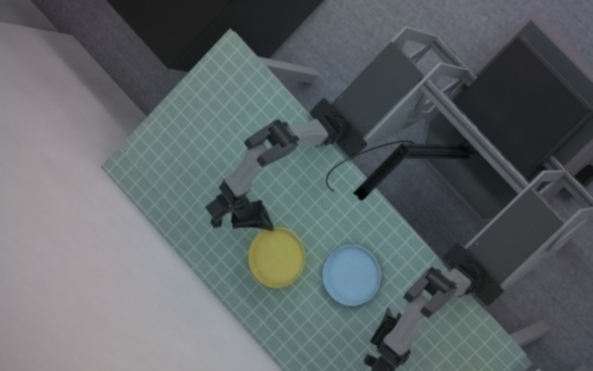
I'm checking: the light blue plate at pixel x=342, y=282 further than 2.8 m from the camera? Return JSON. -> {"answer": true}
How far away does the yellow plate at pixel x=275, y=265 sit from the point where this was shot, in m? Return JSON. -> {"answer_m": 4.49}
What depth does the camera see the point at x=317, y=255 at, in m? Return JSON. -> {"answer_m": 4.53}
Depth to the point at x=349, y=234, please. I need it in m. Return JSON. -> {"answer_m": 4.49}
